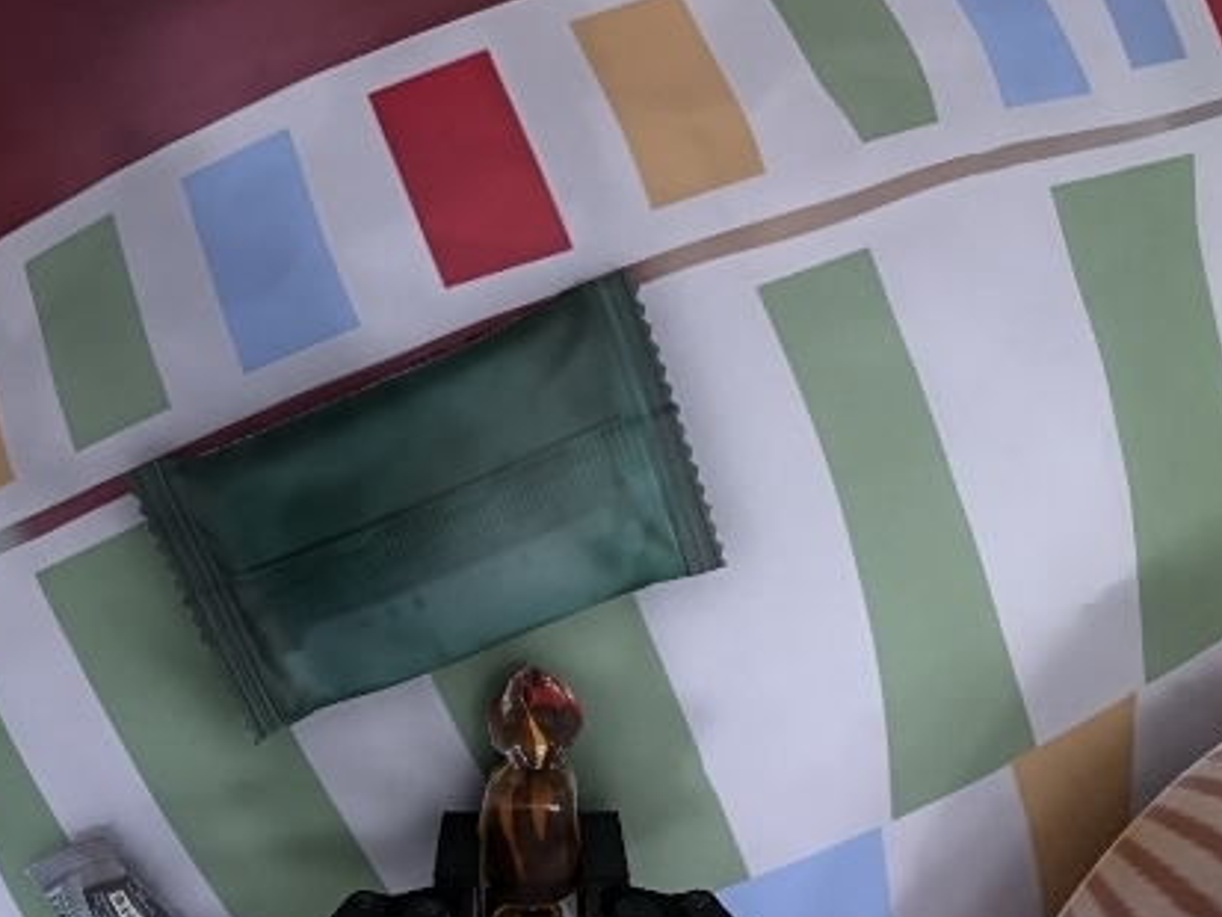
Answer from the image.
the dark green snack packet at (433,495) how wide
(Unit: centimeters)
4.8 cm
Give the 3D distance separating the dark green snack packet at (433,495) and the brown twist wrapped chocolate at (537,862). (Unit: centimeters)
6.7 cm
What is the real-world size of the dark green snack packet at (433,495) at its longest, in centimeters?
8.9 cm
